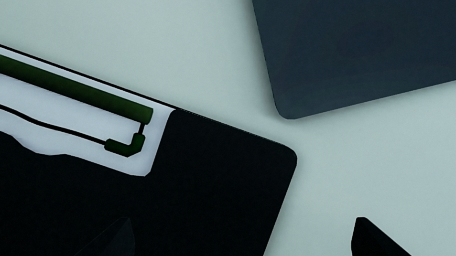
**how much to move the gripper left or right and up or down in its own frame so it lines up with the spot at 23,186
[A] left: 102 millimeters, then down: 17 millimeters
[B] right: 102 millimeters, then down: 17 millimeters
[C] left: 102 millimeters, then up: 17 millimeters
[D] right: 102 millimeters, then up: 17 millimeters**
A

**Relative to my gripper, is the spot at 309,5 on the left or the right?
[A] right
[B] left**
A

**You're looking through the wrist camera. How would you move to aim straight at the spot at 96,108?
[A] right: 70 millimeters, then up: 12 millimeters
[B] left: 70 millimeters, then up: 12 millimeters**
B

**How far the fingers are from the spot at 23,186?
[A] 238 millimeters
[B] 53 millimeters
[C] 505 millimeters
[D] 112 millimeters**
D

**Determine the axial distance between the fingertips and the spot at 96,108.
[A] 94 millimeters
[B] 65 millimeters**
B

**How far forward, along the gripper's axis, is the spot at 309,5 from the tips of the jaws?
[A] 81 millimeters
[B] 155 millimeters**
A

